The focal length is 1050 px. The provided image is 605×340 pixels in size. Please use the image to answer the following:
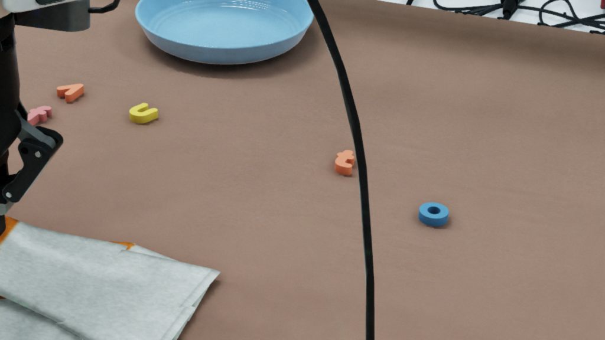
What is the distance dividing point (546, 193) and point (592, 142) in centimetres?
11.4

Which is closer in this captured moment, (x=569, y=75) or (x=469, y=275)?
(x=469, y=275)

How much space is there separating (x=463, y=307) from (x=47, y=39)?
606 millimetres

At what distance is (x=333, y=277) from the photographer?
821mm

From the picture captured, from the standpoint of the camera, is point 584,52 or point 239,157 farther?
point 584,52

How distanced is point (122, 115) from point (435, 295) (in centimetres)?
38.6

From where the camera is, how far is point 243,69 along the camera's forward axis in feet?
3.696

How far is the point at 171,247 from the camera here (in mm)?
846

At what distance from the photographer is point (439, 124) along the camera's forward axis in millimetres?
1040

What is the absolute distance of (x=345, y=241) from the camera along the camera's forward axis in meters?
0.863

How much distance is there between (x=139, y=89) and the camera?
107.8cm

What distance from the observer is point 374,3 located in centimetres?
129.8

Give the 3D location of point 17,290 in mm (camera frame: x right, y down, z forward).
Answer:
(-208, 88, 771)

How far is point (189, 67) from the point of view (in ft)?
3.692

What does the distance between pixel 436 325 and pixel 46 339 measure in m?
0.281

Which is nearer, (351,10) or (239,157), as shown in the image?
(239,157)

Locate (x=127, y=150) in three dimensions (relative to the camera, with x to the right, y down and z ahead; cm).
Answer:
(-16.1, -1.8, 97.2)

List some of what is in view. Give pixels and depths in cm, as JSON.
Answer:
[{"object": "pink letter", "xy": [42, 111], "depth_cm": 101.1}]
